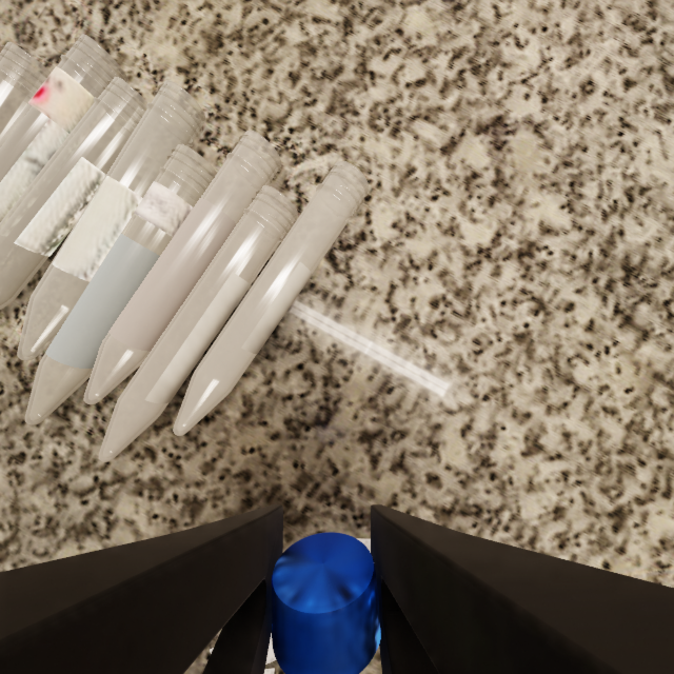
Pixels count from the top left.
If I'm looking through this camera, how far away is the blue cap at pixel (x=306, y=575)?
=> About 0.050 meters.
If I'm looking through this camera, how far away is pixel (x=569, y=141)?
=> About 0.118 meters.
If I'm looking through this camera, how far away is pixel (x=347, y=461)?
=> About 0.110 meters.
